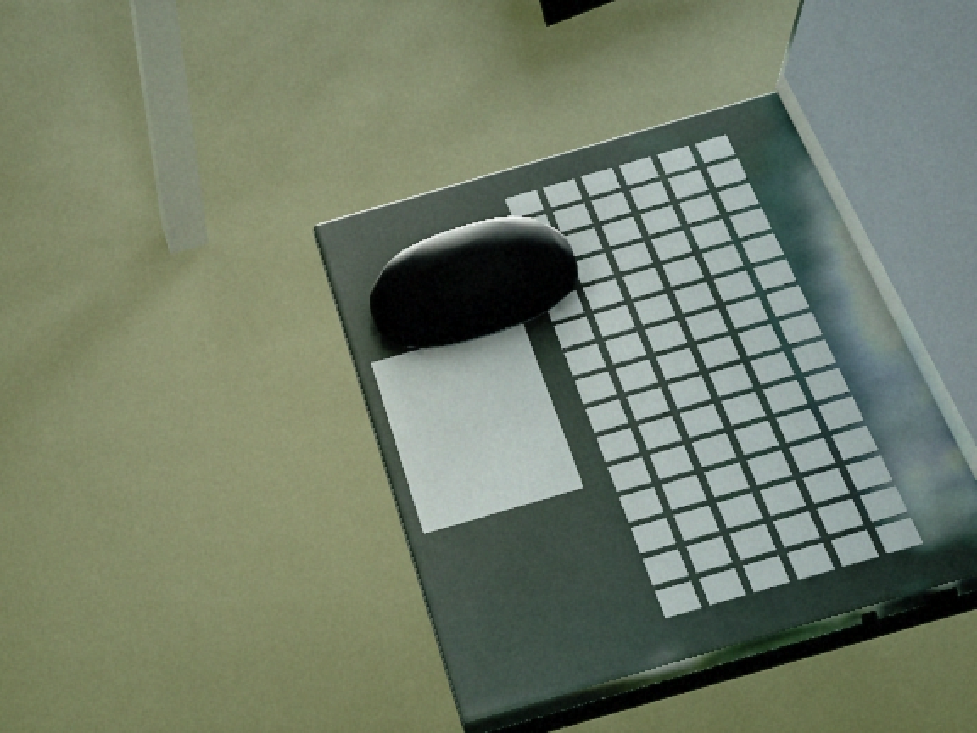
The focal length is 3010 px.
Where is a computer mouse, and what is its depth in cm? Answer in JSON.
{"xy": [406, 302], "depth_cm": 133.4}
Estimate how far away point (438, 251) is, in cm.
134.2
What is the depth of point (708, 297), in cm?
133.1
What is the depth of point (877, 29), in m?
1.302
